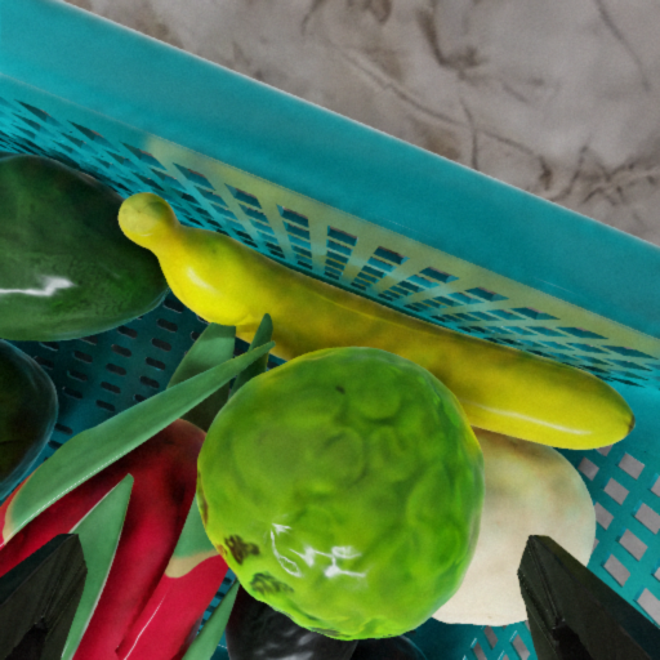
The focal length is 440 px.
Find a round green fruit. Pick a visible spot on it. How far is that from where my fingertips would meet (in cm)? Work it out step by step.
Where the fingertips would meet: at (307, 554), depth ~ 9.5 cm
Round green fruit: at (379, 445), depth ~ 9.1 cm
Forward = object depth - fingertip depth = 9.1 - 9.5 = -0.4 cm
Right of the fingertips ~ 1.5 cm
Down from the fingertips ~ -2.5 cm
Straight-line distance = sqrt(forward**2 + right**2 + down**2) = sqrt((-0.4)**2 + 1.5**2 + (-2.5)**2) = 2.9 cm
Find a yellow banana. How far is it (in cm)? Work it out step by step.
Pixel: (226, 264)
Edge pixels: (131, 240), (618, 441)
Size in the image = sqrt((618 - 131)**2 + (441 - 240)**2) = 527 px
Actual size ~ 14.7 cm
Depth = focal length * actual size / size in the image = 440 * 14.7 / 527 = 12.3 cm
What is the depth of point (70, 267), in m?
0.12
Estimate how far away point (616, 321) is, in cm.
7.1
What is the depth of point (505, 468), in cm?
13.8
